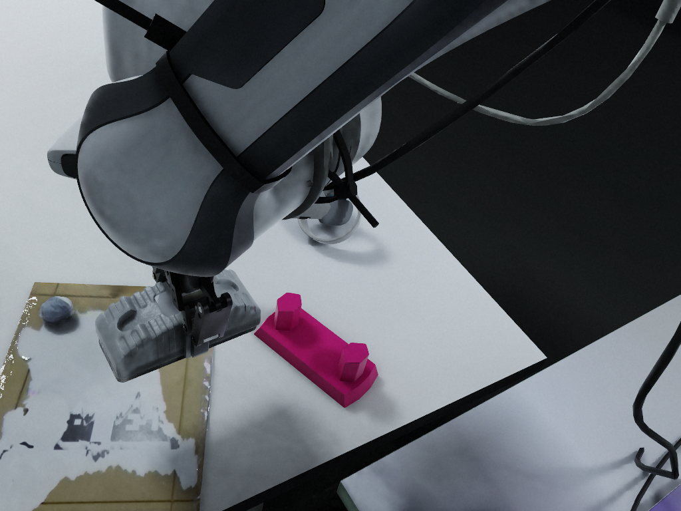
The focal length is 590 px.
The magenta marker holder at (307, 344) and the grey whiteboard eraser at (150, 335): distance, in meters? 0.214
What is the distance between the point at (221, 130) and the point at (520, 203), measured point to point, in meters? 2.189
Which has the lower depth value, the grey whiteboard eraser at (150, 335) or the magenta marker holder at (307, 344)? grey whiteboard eraser
